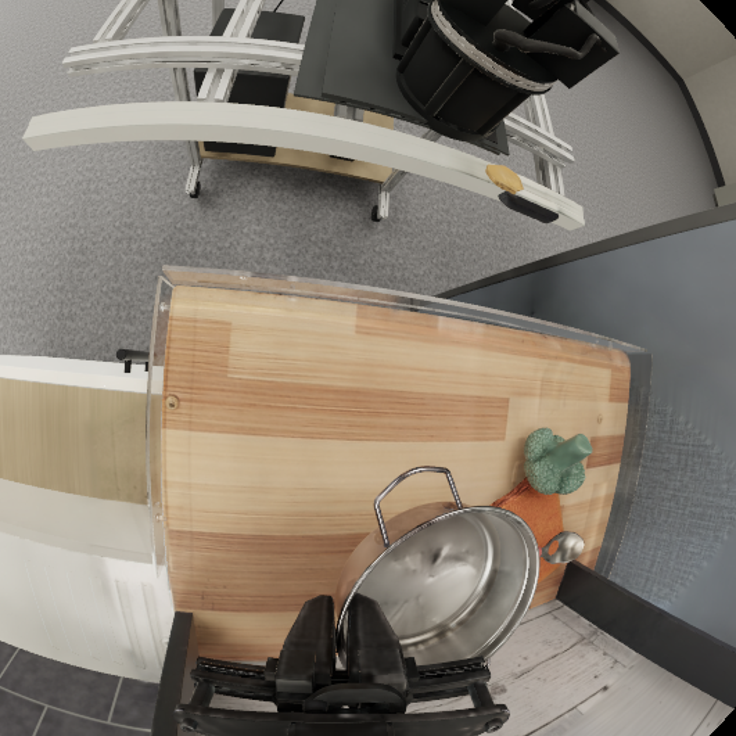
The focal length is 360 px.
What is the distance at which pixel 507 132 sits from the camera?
25.9 cm

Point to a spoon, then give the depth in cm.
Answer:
(573, 544), 25.3 cm

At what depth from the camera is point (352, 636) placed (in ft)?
0.328

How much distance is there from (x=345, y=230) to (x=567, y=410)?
2.297ft

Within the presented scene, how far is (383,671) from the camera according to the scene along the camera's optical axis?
81 millimetres

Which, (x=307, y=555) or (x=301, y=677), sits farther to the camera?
(x=307, y=555)

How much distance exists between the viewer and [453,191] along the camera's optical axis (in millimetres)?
919

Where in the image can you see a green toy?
(550, 465)

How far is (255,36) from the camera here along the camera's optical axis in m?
0.403

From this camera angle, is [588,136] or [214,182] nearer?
[214,182]

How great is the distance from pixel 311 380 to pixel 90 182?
899 millimetres

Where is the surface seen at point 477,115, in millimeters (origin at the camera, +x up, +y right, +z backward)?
(172, 78, -194)

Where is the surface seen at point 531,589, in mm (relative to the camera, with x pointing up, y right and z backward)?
(-108, 83, -140)

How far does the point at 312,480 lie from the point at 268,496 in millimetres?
27

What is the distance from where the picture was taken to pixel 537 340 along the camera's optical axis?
24.9cm

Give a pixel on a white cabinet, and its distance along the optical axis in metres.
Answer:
(74,374), 0.243 metres

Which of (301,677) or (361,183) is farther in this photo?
(361,183)

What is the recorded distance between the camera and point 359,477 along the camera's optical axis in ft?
0.674

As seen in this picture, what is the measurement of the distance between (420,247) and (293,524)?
0.820 metres

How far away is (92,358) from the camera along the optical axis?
2.071 feet
